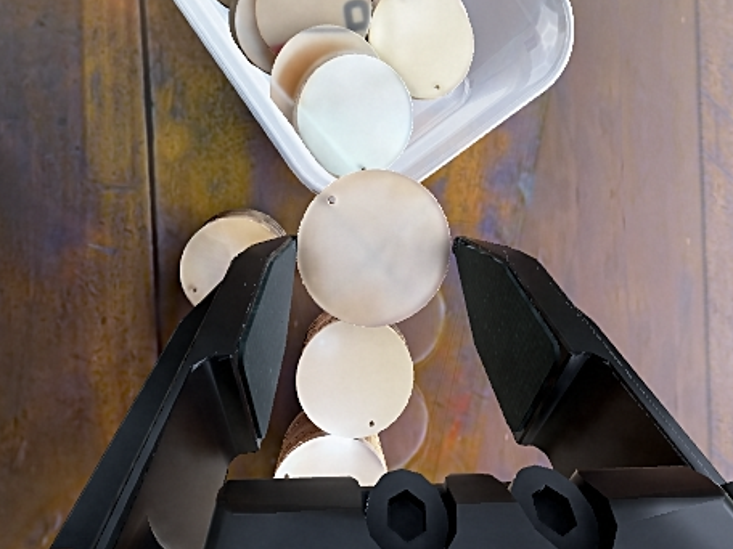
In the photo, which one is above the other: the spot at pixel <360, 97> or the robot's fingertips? The spot at pixel <360, 97>
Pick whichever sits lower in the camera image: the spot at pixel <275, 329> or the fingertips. The spot at pixel <275, 329>
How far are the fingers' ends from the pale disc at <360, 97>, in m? Around 0.068 m
